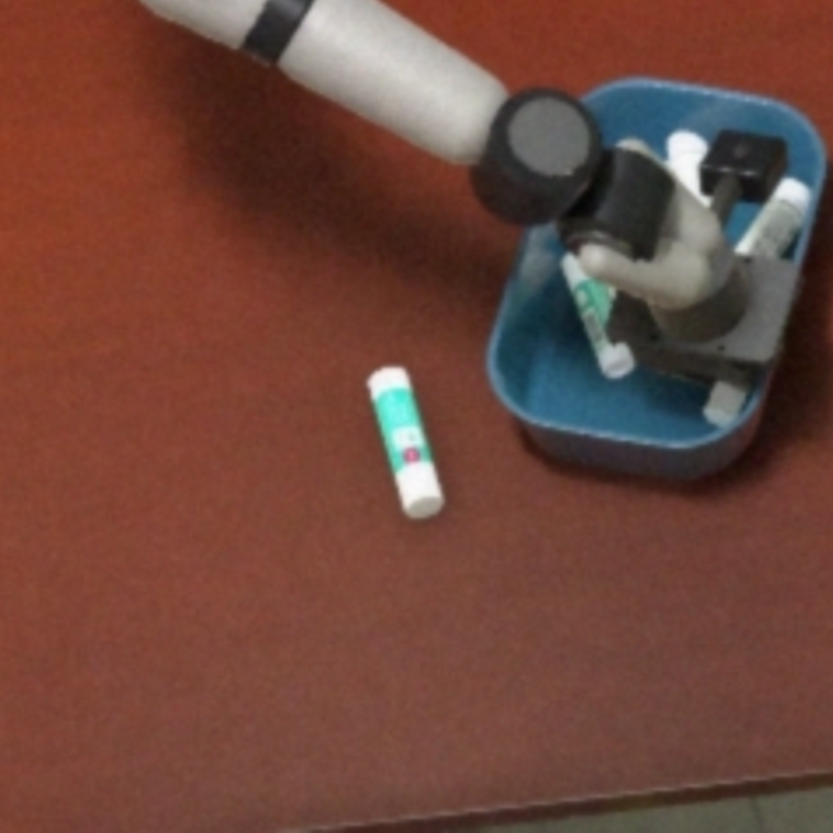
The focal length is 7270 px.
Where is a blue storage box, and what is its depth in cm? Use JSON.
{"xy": [565, 390], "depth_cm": 422.3}
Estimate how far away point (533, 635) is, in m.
4.139
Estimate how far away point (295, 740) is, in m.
4.115
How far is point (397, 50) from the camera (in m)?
3.988
